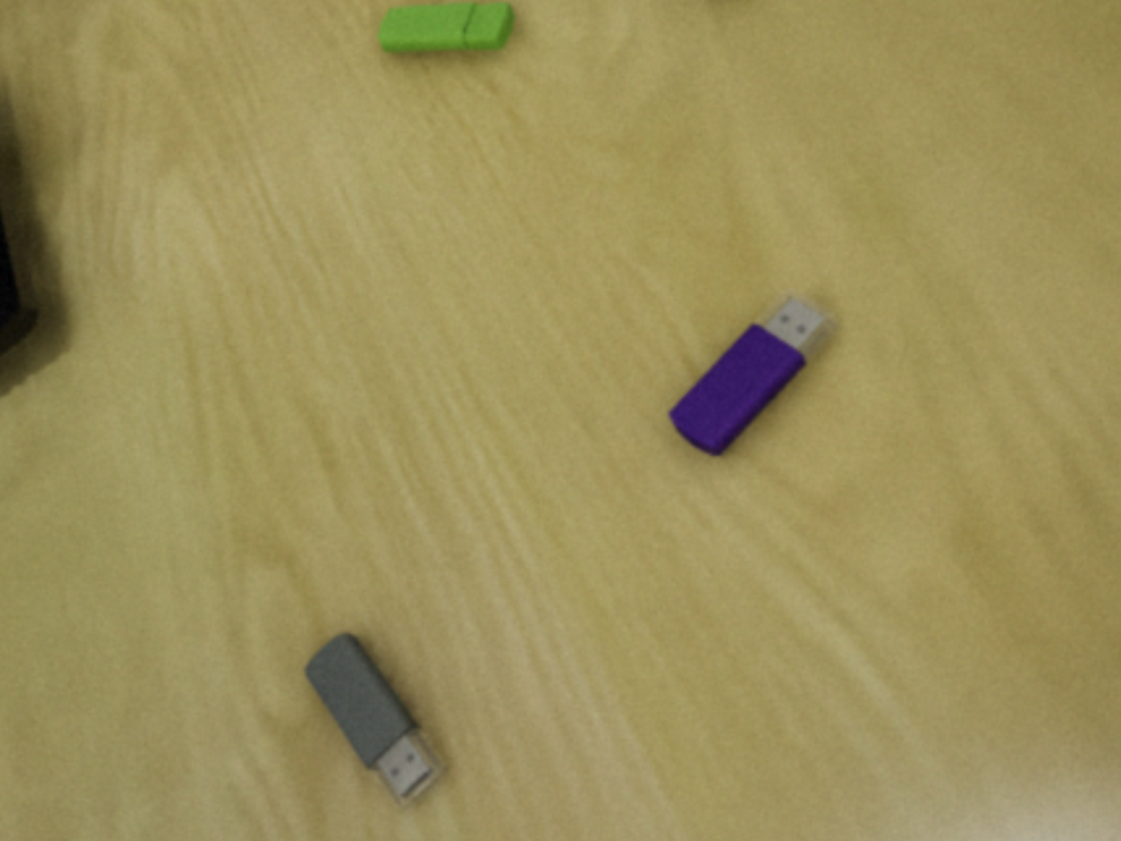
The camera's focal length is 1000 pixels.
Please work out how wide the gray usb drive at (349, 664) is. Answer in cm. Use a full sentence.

The width of the gray usb drive at (349, 664) is 1.9 cm.

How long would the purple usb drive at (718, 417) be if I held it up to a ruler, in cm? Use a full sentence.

The actual length of the purple usb drive at (718, 417) is close to 3.9 cm.

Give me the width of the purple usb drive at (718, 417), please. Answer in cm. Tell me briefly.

The purple usb drive at (718, 417) measures 2.0 cm across.

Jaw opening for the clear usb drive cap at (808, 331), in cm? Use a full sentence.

The clear usb drive cap at (808, 331) is roughly 1.9 cm across.

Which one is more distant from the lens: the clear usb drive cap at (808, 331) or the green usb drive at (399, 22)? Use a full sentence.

Of the two, the clear usb drive cap at (808, 331) and the green usb drive at (399, 22), the farther is the green usb drive.

